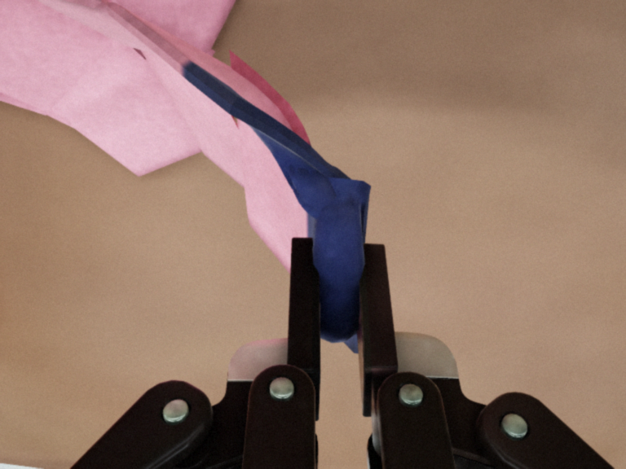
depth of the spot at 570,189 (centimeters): 35.1
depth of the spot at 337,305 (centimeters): 12.5
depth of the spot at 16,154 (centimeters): 33.2
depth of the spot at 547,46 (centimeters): 28.5
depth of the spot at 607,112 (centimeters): 31.2
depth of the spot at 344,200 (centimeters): 12.7
